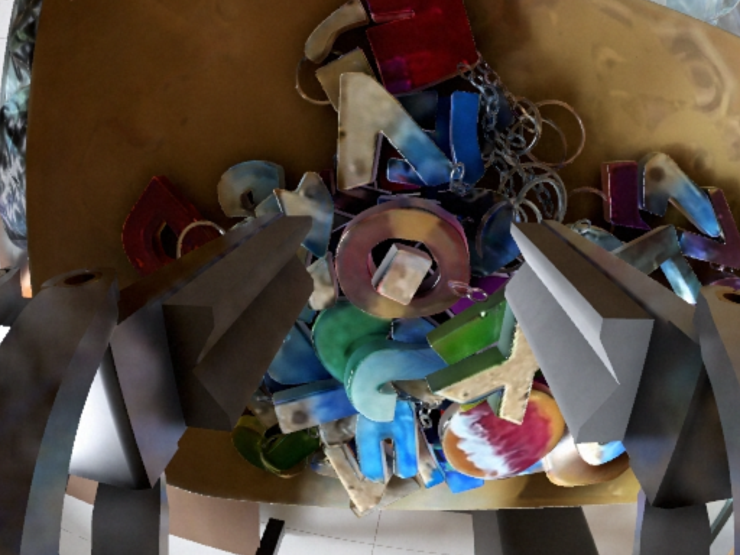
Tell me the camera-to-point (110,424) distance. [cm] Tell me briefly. 4.9 cm.
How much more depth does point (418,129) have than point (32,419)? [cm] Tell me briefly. by 12.2 cm
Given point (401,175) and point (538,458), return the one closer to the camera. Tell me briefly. Point (401,175) is closer.
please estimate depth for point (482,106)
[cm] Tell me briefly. It's 14.8 cm away.
